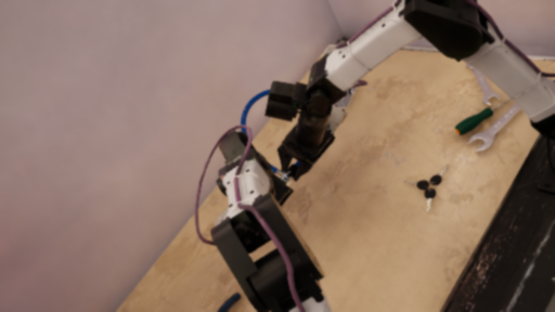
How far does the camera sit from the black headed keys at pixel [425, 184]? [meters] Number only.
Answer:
1.100
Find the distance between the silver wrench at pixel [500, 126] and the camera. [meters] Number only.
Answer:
1.106
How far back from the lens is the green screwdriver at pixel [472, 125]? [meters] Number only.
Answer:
1.125
